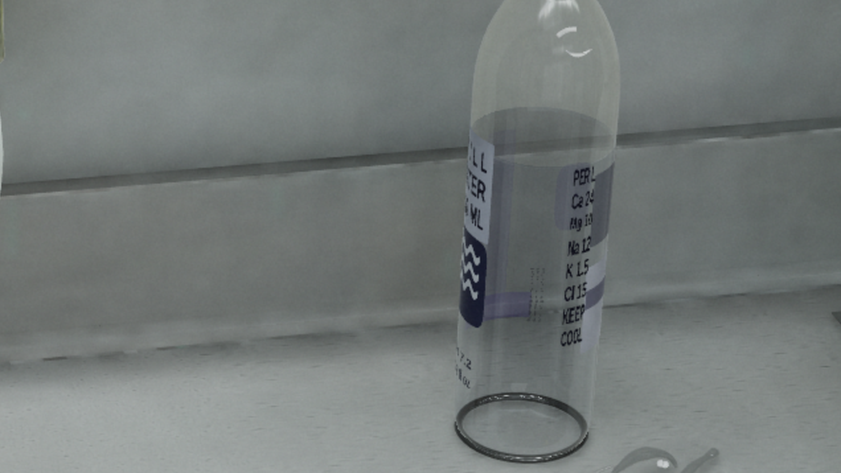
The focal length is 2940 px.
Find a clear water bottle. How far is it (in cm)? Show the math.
Position in the image: (528, 163)
Endpoints: (464, 209), (609, 220)
Span in the image = √((609 − 464)² + (220 − 209)²) = 145 px
Physical span ≈ 7.7 cm
Depth = focal length × physical span / span in the image = 2940 × 7.7 / 145 = 156.1 cm
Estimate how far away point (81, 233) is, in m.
1.683
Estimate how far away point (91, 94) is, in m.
1.664
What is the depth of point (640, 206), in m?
1.758
